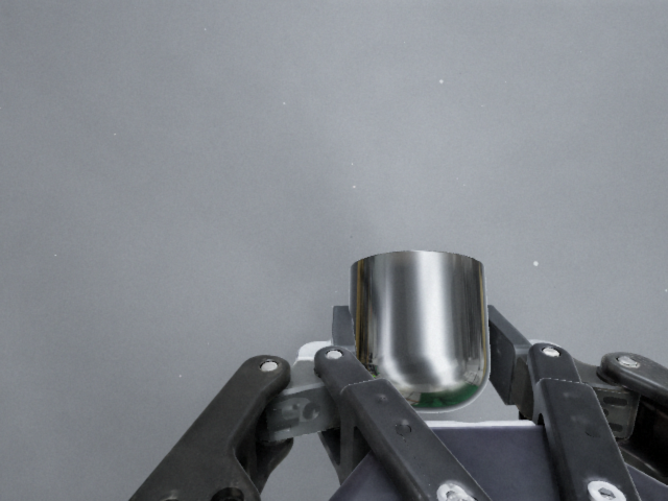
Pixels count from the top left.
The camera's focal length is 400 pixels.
<question>Which lies at a shorter distance from the camera: point (606, 424) or point (315, 371)?</question>
<answer>Point (606, 424).</answer>
<question>From the camera, how far is point (564, 118)?</question>
<answer>0.24 m.</answer>
<question>Range to point (652, 348)?</question>
<answer>0.22 m.</answer>
<question>Depth estimate for point (650, 426), please.</question>
<answer>0.12 m.</answer>
<question>need distance point (606, 424) to point (71, 136)</question>
<answer>0.27 m.</answer>
